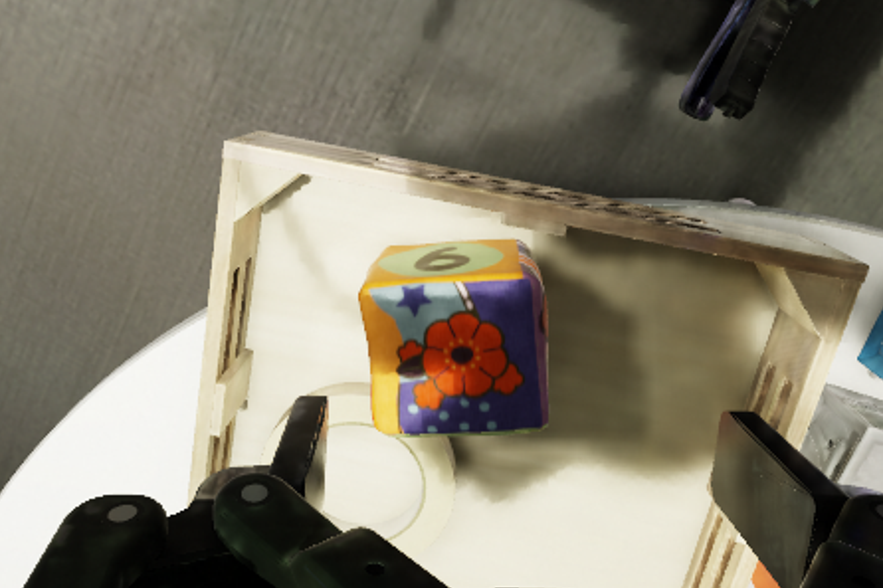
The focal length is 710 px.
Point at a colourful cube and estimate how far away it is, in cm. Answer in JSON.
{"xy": [442, 343], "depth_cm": 31.3}
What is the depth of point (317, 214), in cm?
38.3
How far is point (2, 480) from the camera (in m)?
1.322
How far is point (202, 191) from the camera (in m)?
1.148
